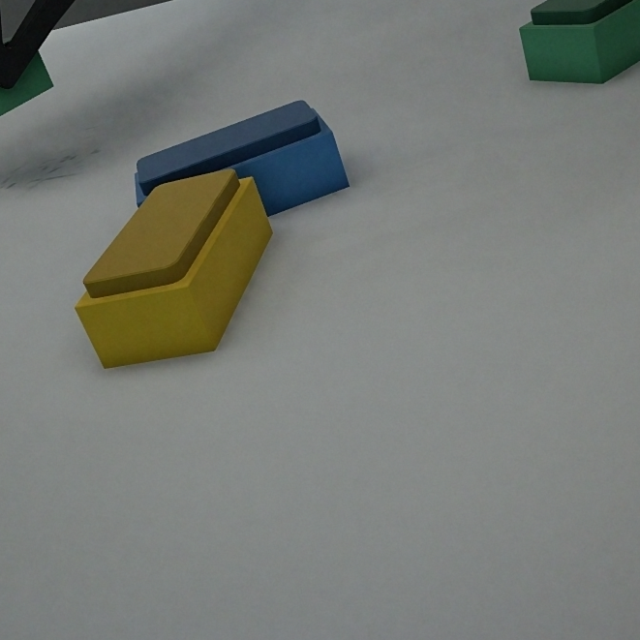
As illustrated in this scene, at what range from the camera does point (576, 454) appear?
16.4cm

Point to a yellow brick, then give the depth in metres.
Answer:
[148,271], 0.229 metres

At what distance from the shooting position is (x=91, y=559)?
0.18 metres

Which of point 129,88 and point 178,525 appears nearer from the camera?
point 178,525

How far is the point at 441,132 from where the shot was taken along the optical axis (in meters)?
0.32

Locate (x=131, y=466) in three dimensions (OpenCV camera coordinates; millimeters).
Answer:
(-40, 31, 202)

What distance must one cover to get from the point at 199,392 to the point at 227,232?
0.05 metres

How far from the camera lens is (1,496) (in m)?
0.21

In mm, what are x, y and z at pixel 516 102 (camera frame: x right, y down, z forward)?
(66, -73, 319)

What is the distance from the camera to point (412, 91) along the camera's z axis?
0.36 m

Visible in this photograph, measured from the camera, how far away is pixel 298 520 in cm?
17.1

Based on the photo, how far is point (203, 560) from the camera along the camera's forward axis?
170mm

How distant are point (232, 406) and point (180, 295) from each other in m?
0.03

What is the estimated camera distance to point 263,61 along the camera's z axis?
479 mm

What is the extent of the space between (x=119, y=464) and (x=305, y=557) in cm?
5.9

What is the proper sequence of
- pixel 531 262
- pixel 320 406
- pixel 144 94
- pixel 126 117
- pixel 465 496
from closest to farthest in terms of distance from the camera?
pixel 465 496 → pixel 320 406 → pixel 531 262 → pixel 126 117 → pixel 144 94

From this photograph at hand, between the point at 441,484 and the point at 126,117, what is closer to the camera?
the point at 441,484

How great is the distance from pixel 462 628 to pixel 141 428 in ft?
0.32
